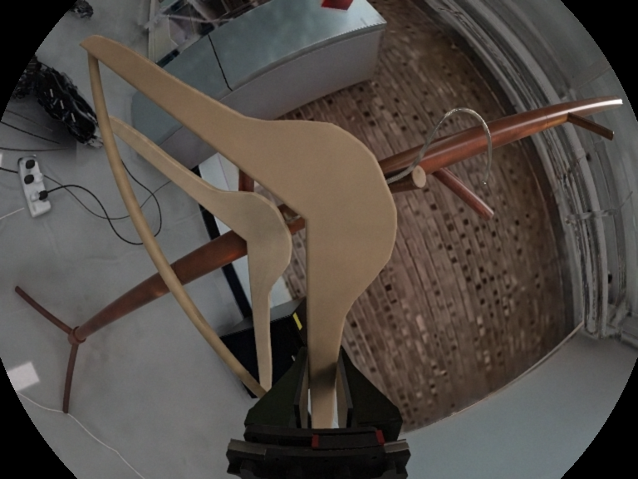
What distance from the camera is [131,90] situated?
99.5 centimetres

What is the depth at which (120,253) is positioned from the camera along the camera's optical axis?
74.2 centimetres

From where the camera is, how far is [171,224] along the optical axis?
1148mm

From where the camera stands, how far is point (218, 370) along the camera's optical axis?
1.009 m

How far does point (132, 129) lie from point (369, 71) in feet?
4.913

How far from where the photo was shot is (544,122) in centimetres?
18.0

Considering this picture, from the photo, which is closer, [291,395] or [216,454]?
[291,395]

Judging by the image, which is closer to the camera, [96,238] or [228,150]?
[228,150]

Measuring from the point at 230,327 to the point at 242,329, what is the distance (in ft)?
0.824

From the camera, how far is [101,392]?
0.406 meters

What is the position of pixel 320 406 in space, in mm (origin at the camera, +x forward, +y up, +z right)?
(153, -132, 1)

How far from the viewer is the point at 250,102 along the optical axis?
1.096 metres

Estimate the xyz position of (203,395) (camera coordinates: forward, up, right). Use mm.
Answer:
(826, -723, -538)

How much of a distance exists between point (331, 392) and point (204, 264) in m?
0.184

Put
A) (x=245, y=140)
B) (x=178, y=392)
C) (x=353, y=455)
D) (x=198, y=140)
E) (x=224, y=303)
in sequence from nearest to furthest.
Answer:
1. (x=353, y=455)
2. (x=245, y=140)
3. (x=178, y=392)
4. (x=198, y=140)
5. (x=224, y=303)

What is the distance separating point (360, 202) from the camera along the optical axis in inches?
4.42

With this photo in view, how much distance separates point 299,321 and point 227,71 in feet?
4.211

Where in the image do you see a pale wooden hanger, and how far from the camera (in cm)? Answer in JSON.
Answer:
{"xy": [298, 150], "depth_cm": 10.5}
